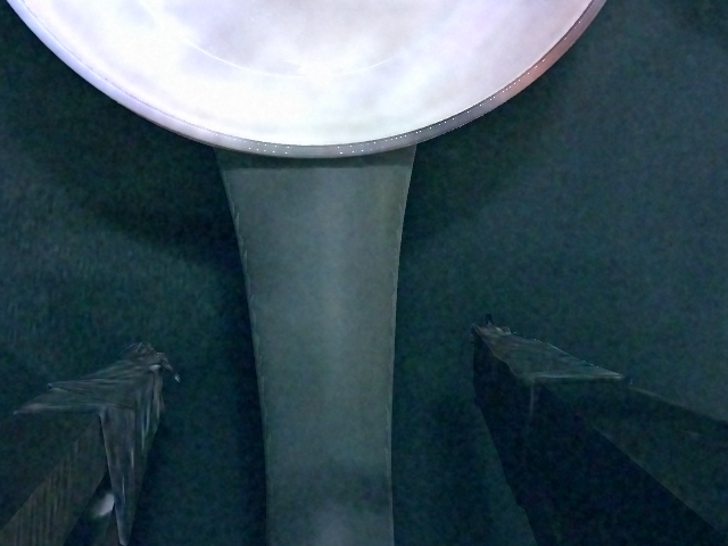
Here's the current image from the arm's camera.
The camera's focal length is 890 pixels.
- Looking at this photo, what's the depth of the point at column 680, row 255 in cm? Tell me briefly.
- About 17.7 cm from the camera.
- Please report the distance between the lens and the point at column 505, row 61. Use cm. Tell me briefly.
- About 16.0 cm.
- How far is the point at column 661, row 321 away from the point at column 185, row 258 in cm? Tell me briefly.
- Around 9.4 cm.
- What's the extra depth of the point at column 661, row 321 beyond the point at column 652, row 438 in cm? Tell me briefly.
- About 7.5 cm further away.
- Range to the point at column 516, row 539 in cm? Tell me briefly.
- 17.3 cm, roughly.
